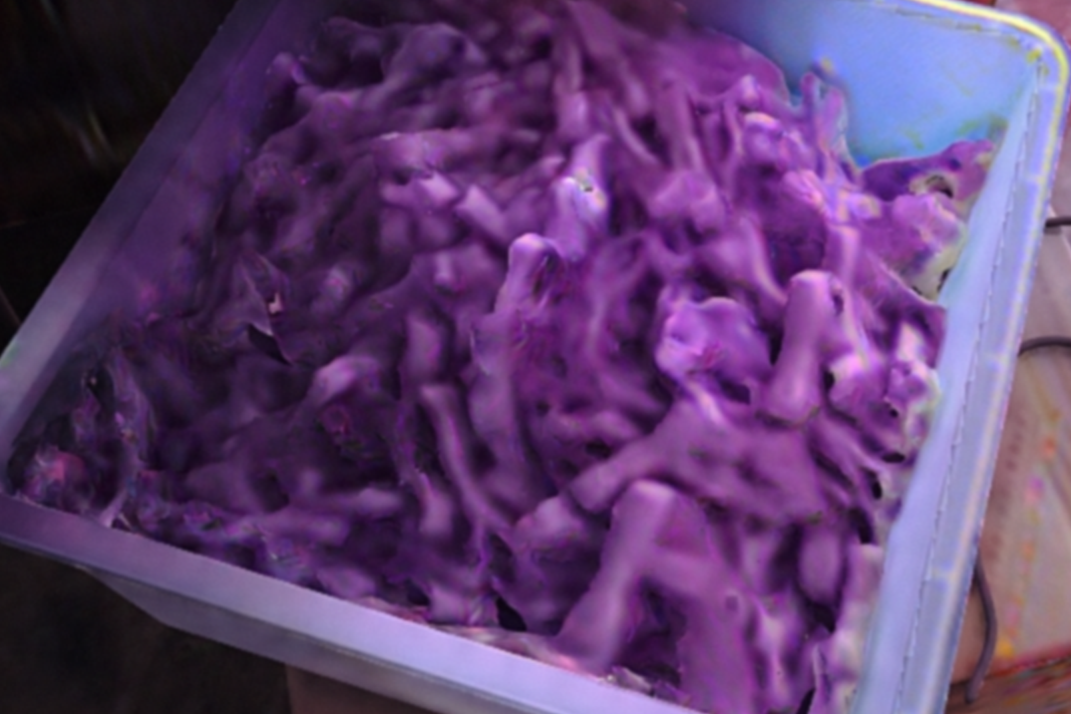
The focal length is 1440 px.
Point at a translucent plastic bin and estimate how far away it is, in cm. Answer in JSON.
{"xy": [148, 240], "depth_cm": 47.6}
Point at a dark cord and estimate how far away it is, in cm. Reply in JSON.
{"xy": [1064, 340], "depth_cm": 61.5}
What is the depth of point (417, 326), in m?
0.46
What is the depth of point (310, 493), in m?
0.45
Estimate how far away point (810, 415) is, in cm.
47.7
